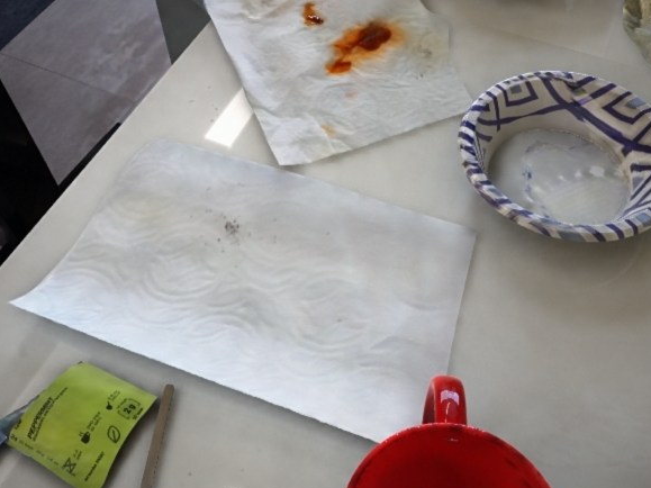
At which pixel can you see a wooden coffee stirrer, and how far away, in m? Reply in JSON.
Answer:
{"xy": [146, 478], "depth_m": 0.372}

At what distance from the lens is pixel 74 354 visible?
41.7 cm

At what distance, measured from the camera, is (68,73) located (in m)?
1.805

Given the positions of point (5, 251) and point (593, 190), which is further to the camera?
point (5, 251)

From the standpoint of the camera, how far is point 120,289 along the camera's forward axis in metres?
0.437

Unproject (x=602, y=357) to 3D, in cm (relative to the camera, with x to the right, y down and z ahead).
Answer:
(17.2, 7.0, 41.2)

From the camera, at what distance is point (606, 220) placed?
1.529ft

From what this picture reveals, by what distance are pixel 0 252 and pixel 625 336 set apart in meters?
1.209

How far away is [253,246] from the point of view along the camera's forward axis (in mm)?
457

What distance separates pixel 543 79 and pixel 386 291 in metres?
0.205

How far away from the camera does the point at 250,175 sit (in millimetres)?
490

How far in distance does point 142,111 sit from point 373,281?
241 millimetres

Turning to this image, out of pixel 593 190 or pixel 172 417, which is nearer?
pixel 172 417

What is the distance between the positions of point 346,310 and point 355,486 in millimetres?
170

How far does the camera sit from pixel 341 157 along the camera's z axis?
50.2 centimetres

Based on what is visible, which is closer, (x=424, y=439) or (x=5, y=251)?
(x=424, y=439)

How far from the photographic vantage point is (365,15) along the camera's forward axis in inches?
22.98

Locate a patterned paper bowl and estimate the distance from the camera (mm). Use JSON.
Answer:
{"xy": [521, 128], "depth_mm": 510}

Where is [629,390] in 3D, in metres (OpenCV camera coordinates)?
(0.183, 0.088, 0.400)

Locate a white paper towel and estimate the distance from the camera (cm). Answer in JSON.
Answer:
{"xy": [235, 238], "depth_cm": 46.0}
